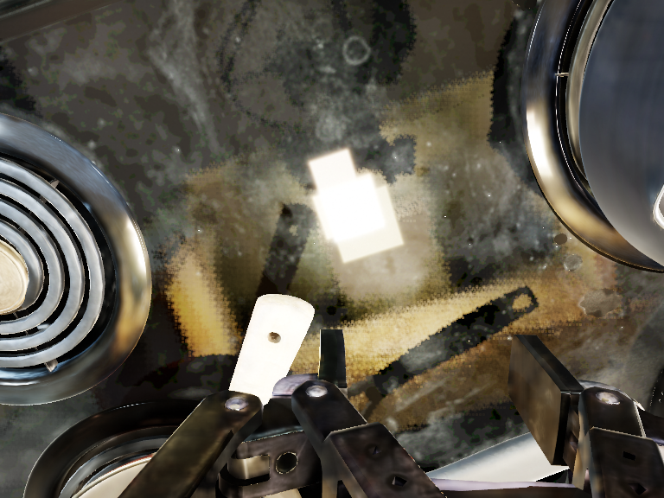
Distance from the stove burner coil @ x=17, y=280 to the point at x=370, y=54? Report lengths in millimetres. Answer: They're about 244 mm apart.
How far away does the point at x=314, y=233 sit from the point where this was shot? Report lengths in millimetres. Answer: 312 mm or so.
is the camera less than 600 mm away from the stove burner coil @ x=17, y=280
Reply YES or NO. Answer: YES
